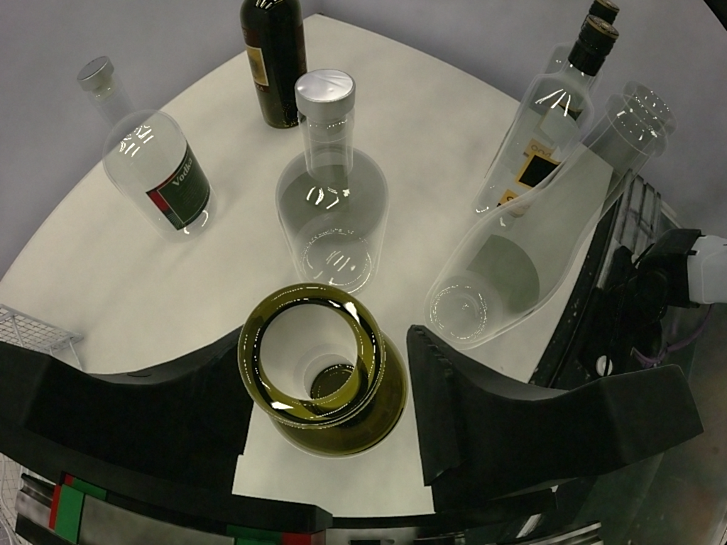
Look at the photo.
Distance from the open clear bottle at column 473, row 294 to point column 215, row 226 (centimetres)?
32.1

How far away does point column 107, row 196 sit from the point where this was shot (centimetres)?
41.4

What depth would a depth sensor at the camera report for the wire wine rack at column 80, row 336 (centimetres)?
32.3

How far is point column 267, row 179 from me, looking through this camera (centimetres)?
42.7

